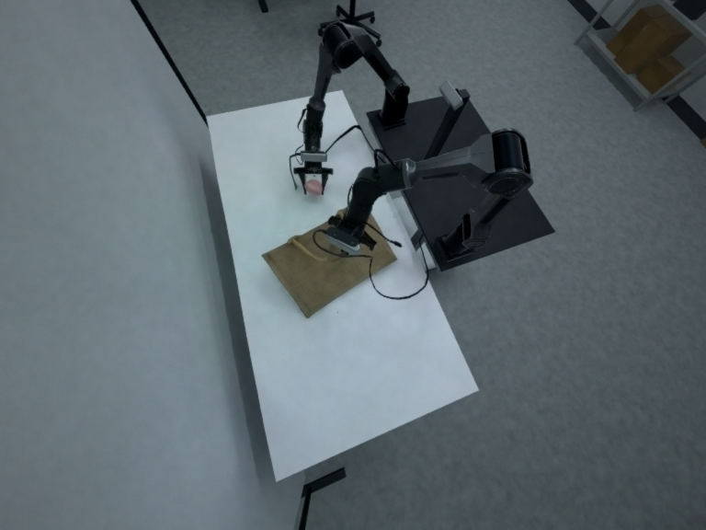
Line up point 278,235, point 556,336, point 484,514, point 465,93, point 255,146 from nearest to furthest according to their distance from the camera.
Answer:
point 465,93 < point 278,235 < point 255,146 < point 484,514 < point 556,336

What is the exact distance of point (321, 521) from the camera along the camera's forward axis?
1211 millimetres

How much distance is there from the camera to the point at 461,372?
774 millimetres

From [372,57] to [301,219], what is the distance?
0.556 metres

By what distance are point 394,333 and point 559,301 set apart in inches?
62.05

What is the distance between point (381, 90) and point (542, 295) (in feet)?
7.208

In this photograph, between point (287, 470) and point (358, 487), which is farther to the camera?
point (358, 487)

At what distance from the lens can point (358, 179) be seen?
48.1 centimetres

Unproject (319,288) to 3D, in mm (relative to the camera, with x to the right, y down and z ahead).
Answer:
(-114, 80, 798)

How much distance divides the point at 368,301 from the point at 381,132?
689 mm

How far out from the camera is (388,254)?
840 mm

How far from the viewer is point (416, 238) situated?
93.1 centimetres

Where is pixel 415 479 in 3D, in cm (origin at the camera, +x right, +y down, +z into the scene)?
(34.7, 118.3, 129.0)

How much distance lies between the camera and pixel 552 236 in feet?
5.958

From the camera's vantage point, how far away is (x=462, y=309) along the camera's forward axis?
1597 mm

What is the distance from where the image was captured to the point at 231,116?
3.399 ft

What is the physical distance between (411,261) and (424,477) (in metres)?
1.268

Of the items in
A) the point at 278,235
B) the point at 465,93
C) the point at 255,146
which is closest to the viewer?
the point at 465,93

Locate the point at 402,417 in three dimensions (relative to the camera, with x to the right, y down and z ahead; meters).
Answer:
(0.152, 0.470, 0.724)

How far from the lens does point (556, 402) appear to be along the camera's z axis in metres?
1.456

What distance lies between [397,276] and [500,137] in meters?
0.536

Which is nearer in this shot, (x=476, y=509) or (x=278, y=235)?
(x=278, y=235)

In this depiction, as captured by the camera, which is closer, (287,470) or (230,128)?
(287,470)
